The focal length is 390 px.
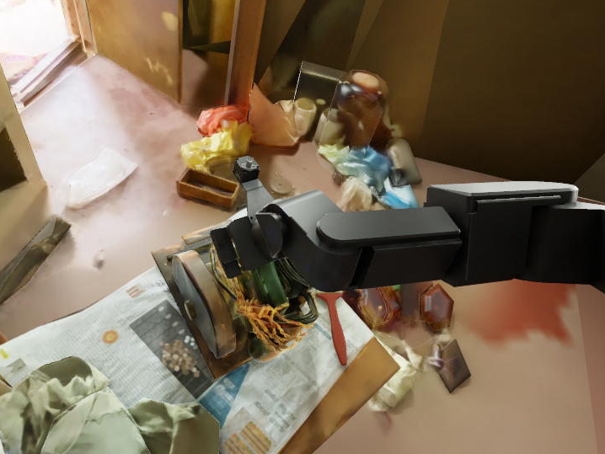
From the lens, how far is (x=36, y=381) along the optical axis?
20.31 inches

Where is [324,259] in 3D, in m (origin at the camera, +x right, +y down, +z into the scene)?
(0.022, 0.031, 0.379)

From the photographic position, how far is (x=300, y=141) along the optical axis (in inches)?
92.02

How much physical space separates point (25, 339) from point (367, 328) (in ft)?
1.87

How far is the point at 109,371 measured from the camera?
0.60m

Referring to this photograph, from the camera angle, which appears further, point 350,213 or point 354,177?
point 354,177

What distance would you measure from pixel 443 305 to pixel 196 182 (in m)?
1.27

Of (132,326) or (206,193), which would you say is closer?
(132,326)

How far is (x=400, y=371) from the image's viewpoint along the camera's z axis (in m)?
1.46

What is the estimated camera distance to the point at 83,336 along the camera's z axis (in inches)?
24.63

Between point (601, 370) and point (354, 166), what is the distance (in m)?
1.48

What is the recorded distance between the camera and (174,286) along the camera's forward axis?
0.71 meters

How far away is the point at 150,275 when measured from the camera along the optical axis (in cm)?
72.2

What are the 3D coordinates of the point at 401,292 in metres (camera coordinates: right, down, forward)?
(0.435, 0.288, 1.728)

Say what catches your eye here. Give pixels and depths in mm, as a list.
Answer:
- small box [206, 181]: 1920 mm
- transparent brown container [372, 94]: 1885 mm
- orange-brown cardboard [263, 116]: 2162 mm
- reddish-brown hexagon [439, 301]: 1709 mm
- yellow plastic bag [204, 150]: 1982 mm
- flat white scrap [92, 180]: 1757 mm

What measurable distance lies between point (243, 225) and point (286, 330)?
199mm

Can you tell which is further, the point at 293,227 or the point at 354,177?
the point at 354,177

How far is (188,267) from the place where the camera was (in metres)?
0.59
